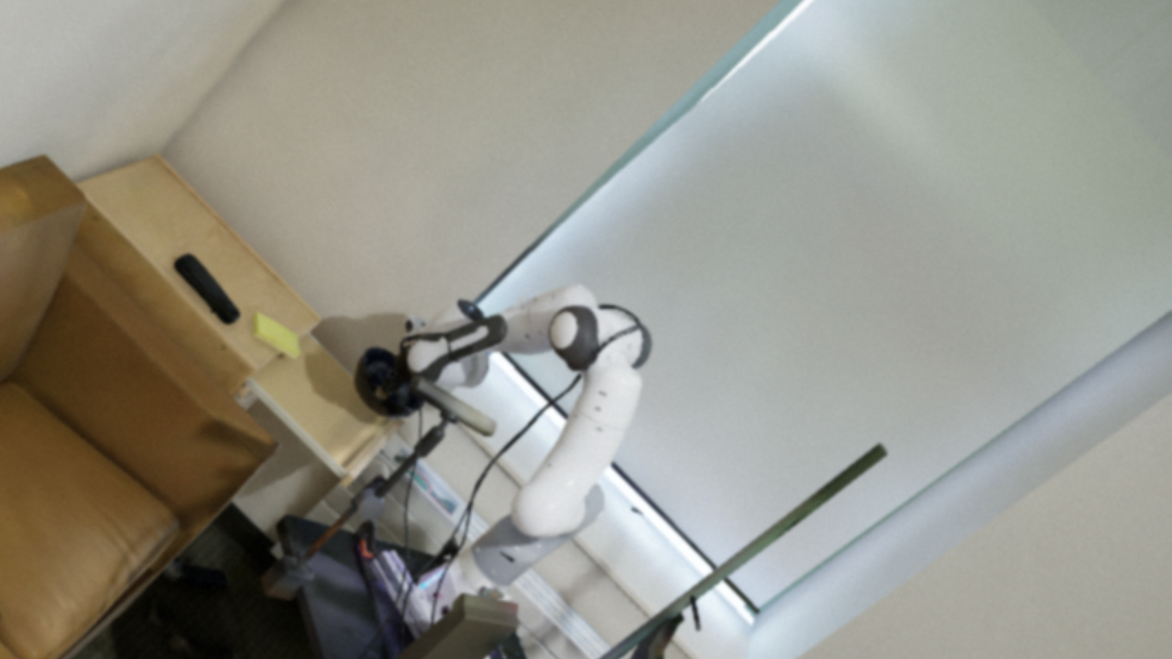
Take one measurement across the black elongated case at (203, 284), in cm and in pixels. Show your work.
Actual size ≈ 18.1 cm
Edges: (180, 257), (236, 322)
Size in pixels = √((236 - 180)² + (322 - 257)²) = 86 px
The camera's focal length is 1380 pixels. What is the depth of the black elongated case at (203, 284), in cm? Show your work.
Distance from the camera = focal length × actual size / size in pixels = 1380 × 18.1 / 86 = 290.4 cm
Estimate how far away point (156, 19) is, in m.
2.552
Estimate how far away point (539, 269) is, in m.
3.613
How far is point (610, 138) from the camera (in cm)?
308.2
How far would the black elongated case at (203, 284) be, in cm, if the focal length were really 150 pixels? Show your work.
Distance from the camera = focal length × actual size / size in pixels = 150 × 18.1 / 86 = 31.6 cm
